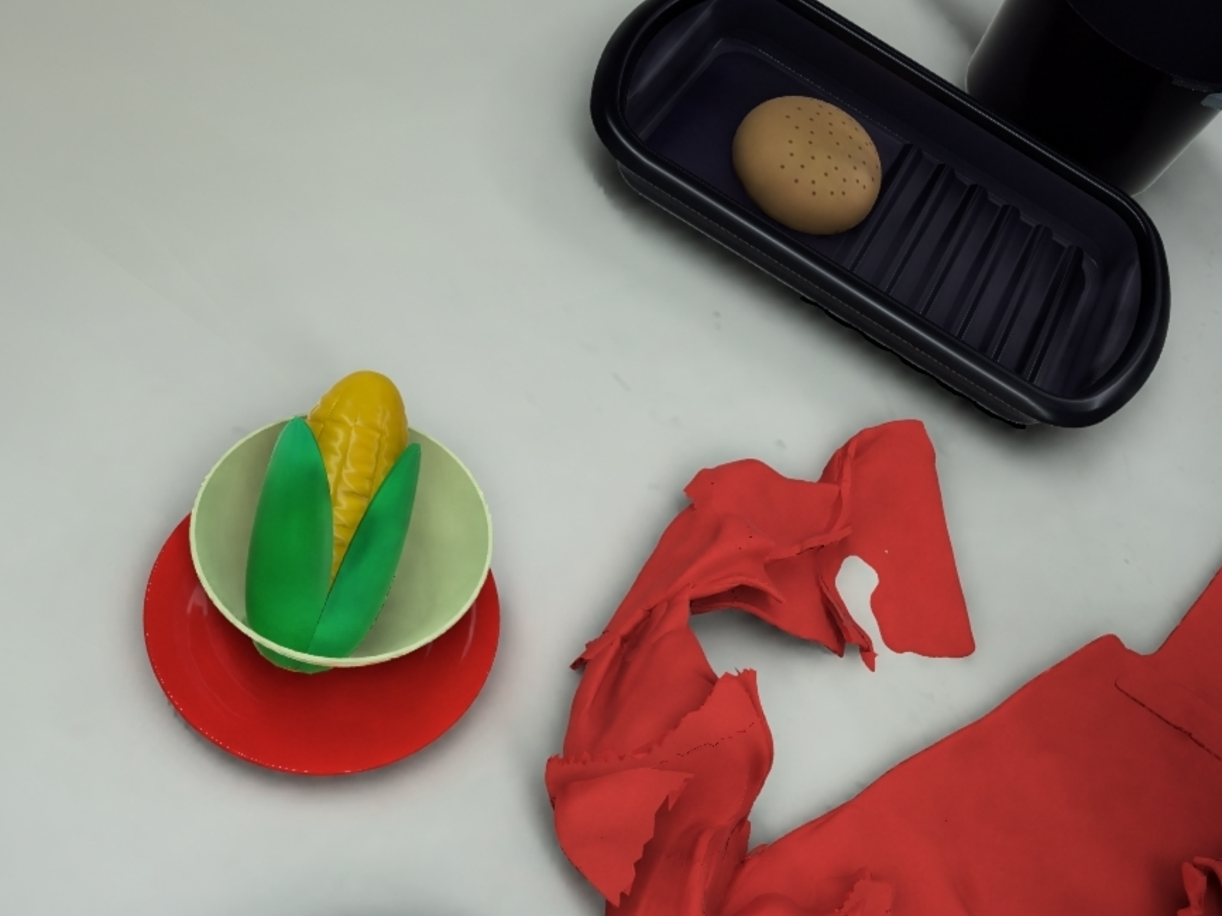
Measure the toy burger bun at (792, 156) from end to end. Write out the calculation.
Physical size ≈ 6.5 cm
Opposite edges: (738, 129), (876, 198)
Size in pixels = √((876 − 738)² + (198 − 129)²) = 154 px
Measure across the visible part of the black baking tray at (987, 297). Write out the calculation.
Physical size ≈ 25.5 cm
Opposite edges: (615, 29), (1155, 365)
Size in pixels = √((1155 − 615)² + (365 − 29)²) = 636 px
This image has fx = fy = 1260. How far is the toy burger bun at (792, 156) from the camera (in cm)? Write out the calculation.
Distance = focal length × physical size ÷ size in pixels = 1260 × 6.5 ÷ 154 = 53.2 cm
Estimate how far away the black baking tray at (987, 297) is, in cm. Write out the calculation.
Distance = focal length × physical size ÷ size in pixels = 1260 × 25.5 ÷ 636 = 50.5 cm
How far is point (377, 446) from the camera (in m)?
0.347
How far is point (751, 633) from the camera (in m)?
0.424
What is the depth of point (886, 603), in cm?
44.6
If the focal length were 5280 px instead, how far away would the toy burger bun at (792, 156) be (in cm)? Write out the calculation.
Distance = focal length × physical size ÷ size in pixels = 5280 × 6.5 ÷ 154 = 222.9 cm
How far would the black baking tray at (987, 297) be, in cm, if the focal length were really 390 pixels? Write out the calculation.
Distance = focal length × physical size ÷ size in pixels = 390 × 25.5 ÷ 636 = 15.6 cm
